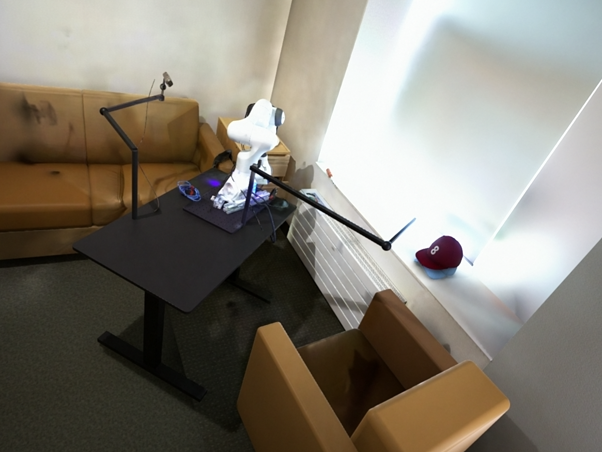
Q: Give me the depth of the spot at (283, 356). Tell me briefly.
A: That's 150 cm.
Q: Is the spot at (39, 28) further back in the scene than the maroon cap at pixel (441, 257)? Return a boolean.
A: true
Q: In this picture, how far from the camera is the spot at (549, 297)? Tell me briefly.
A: The camera is 143 cm from the spot at (549, 297).
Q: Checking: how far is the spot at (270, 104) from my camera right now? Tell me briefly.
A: 213 cm.
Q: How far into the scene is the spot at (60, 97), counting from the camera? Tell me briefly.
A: Roughly 243 cm from the viewpoint.
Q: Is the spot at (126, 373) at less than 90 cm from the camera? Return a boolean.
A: false
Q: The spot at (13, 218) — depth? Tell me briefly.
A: The spot at (13, 218) sits about 215 cm away.
